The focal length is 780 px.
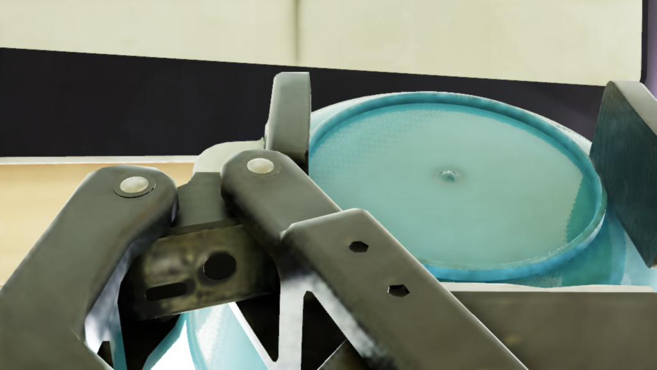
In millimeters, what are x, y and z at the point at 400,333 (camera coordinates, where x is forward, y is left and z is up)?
(81, -7, -15)

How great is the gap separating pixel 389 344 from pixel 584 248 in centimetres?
8.2

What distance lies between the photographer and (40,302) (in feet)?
0.296

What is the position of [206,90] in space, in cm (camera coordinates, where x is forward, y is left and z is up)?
(26.5, 4.1, 3.2)

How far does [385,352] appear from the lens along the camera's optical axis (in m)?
0.080

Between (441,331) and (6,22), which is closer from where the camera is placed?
(441,331)

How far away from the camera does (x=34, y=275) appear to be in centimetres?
9.4

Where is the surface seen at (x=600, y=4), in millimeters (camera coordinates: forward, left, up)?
(421, -147, 97)

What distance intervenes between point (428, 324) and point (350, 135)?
100 mm

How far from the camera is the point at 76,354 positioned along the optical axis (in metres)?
0.083

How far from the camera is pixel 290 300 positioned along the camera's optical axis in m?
0.103

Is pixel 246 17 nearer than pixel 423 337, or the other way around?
pixel 423 337

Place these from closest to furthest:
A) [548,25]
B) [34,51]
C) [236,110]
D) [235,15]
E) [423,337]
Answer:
[423,337]
[34,51]
[236,110]
[548,25]
[235,15]

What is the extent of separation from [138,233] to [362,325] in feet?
0.124

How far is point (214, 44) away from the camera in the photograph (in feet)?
2.120

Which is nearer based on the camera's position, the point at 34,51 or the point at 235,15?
the point at 34,51

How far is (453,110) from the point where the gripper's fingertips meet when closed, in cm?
2.0

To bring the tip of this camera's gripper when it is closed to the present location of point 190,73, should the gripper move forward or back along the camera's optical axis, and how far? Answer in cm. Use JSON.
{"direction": "forward", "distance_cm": 9.2}

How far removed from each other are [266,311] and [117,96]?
145 millimetres

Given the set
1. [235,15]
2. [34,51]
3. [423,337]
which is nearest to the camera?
[423,337]

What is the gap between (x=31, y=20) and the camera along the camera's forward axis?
56.7cm

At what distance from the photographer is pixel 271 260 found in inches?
4.82

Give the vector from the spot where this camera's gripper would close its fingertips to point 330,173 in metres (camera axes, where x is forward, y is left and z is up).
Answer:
(-0.003, 0.026, -0.014)

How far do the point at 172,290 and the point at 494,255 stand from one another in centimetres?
6.2

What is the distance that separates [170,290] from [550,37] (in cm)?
37.9

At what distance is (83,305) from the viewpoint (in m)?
0.091

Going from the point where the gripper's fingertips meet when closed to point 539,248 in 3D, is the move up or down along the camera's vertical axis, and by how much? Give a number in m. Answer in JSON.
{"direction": "down", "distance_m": 0.029}
